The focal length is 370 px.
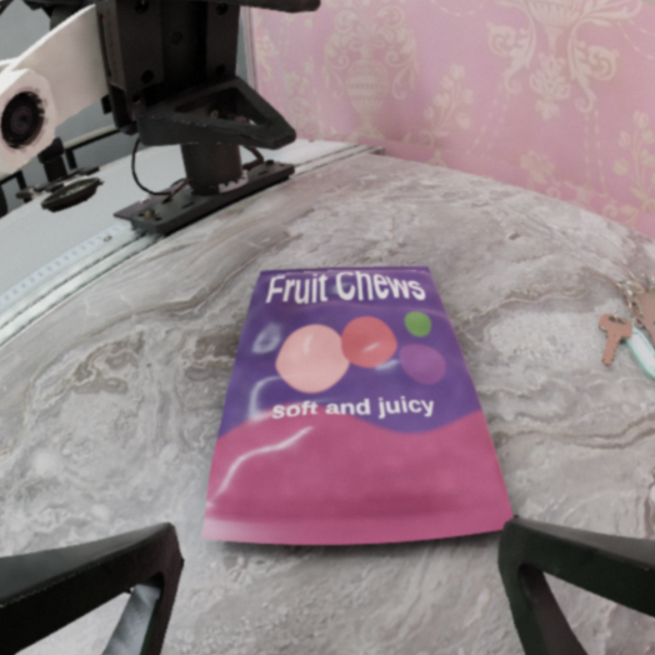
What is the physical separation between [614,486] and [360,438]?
0.115m

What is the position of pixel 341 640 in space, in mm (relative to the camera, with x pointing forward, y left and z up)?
(83, -5, -95)

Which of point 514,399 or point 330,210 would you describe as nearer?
point 514,399

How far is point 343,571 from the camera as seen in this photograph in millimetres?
102

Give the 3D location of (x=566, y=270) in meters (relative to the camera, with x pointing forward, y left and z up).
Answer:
(0.245, -0.187, 0.048)

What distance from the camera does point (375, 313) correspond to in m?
0.172

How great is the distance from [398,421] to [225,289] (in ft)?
0.496

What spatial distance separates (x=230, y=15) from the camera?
0.134 m

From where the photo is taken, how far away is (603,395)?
0.151 metres

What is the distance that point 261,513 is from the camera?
110 mm

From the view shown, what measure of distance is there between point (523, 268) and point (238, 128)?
21.6 centimetres

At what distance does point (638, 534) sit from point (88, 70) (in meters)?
0.312

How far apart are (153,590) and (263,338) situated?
0.120m

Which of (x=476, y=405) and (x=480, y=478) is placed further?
(x=476, y=405)

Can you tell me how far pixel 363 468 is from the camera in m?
0.113

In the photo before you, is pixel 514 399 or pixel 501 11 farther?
pixel 501 11

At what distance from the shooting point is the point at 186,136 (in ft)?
0.464

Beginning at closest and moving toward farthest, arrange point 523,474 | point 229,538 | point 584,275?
point 229,538
point 523,474
point 584,275

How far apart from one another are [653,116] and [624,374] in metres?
0.404

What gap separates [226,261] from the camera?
261 millimetres

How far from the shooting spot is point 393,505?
108 millimetres

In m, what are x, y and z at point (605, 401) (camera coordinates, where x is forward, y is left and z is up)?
(0.148, -0.142, -0.035)

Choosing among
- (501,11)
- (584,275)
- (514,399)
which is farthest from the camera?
(501,11)
